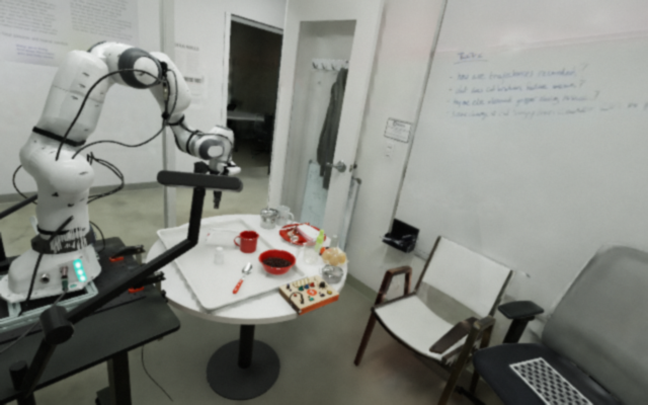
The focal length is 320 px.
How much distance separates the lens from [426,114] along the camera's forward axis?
6.440ft

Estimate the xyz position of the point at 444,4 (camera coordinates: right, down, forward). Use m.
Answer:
(0.682, -1.116, 1.781)

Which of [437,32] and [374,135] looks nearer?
[437,32]

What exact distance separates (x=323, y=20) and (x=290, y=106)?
0.69 m

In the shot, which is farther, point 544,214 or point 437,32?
point 437,32

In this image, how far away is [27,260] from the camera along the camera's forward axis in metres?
0.83

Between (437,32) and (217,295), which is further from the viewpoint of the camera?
(437,32)

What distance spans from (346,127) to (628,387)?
193.7 cm

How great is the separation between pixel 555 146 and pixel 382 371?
1.53m

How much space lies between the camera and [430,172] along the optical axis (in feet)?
6.55

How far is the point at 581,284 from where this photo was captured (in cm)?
142.6

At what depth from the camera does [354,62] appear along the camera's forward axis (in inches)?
84.51

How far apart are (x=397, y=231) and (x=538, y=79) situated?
1173mm

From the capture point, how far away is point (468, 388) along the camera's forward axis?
73.51 inches

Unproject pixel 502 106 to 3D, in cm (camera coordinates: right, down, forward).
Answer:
(93.8, -50.2, 165.8)

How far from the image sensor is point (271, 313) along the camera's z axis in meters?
1.14

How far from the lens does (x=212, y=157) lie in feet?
3.96

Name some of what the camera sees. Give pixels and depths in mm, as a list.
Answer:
- red bowl (274,252): 1449 mm
- chair (410,322): 1738 mm
- wooden busy board (314,291): 1258 mm
- lattice panel (535,373): 1371 mm
